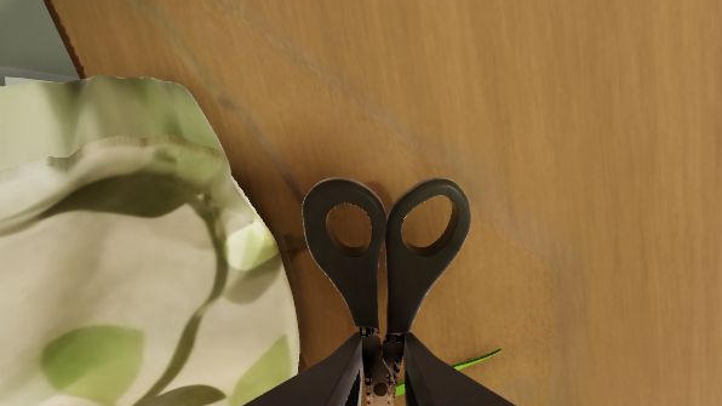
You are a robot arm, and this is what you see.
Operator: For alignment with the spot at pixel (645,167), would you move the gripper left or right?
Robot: right
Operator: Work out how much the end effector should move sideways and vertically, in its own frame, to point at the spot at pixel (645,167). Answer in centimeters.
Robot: right 13.5, up 6.6
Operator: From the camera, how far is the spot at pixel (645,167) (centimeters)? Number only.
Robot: 17.1
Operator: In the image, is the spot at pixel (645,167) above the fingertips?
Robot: yes
